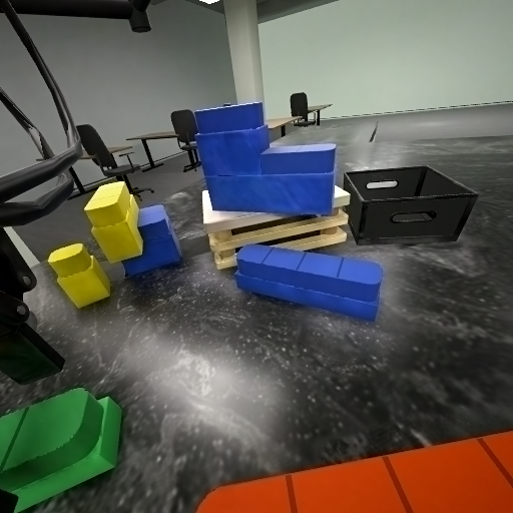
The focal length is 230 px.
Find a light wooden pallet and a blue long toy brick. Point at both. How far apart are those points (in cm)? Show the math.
Light wooden pallet: pixel (233, 219), depth ≈ 23.5 cm
Blue long toy brick: pixel (294, 284), depth ≈ 19.8 cm
Gap across the image ≈ 8.2 cm
Depth gap = 23.5 - 19.8 = 3.7 cm
Total distance = √(gap across the image² + depth gap²) = √(8.2² + 3.7²) = 9.0 cm
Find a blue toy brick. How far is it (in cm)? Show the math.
Pixel: (294, 185)
Edges: (205, 179), (335, 179)
Size in pixels = 335 - 205 = 130 px
Actual size ≈ 12.6 cm
Depth = focal length · actual size / size in pixels = 230 · 12.6 / 130 = 22.3 cm
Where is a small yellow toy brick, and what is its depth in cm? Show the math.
Pixel: (89, 276)
Edges: (62, 247), (96, 301)
Size in pixels = √((96 - 62)² + (301 - 247)²) = 64 px
Actual size ≈ 6.2 cm
Depth = focal length · actual size / size in pixels = 230 · 6.2 / 64 = 22.3 cm
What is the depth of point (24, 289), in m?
0.125
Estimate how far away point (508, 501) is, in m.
0.064
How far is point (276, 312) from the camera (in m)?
0.203
